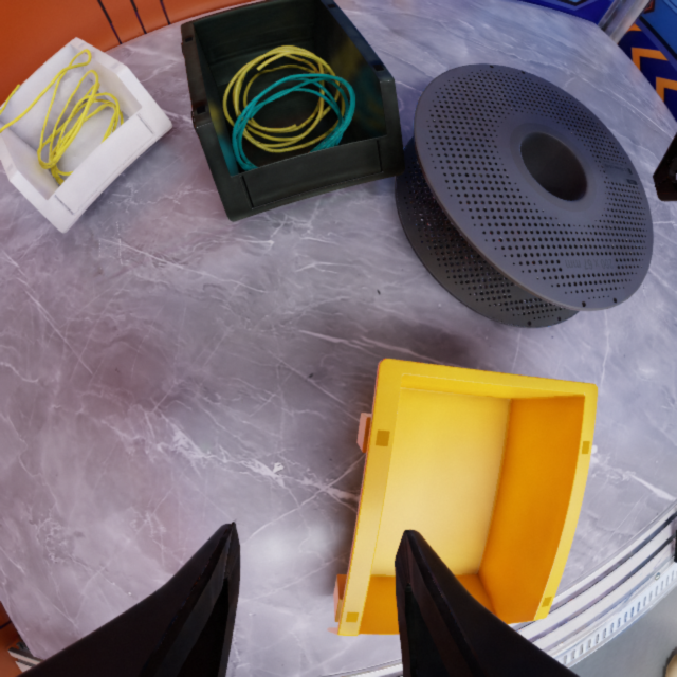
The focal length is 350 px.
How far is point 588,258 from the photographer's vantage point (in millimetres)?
169

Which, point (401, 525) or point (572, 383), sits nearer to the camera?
point (572, 383)

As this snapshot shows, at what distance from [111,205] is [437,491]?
1.096 ft

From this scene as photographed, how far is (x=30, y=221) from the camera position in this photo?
23.0 cm

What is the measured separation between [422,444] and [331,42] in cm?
30.6

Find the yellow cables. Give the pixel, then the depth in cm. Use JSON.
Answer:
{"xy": [63, 147], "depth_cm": 19.7}

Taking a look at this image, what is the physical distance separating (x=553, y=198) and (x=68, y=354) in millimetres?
363

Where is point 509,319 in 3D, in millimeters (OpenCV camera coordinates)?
(122, -13, 228)

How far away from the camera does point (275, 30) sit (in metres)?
0.210

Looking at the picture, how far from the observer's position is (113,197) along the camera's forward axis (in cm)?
23.5

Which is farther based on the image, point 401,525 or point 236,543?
point 401,525

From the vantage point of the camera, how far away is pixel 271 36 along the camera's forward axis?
215 mm

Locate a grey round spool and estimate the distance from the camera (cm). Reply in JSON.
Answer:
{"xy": [510, 174], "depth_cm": 17.4}

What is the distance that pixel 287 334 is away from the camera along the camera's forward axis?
0.741 feet

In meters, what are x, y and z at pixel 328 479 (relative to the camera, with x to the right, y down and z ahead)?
(-0.007, 0.092, 0.215)

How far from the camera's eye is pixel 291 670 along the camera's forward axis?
19.2cm

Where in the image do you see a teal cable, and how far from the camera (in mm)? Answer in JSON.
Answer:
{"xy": [246, 112], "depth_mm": 216}

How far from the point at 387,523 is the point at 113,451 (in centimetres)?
20.2

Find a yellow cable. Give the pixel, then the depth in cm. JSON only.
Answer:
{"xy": [292, 49], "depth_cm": 20.0}

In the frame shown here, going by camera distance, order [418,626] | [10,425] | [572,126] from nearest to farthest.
[418,626] → [572,126] → [10,425]

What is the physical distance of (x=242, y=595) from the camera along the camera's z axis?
20.0 centimetres
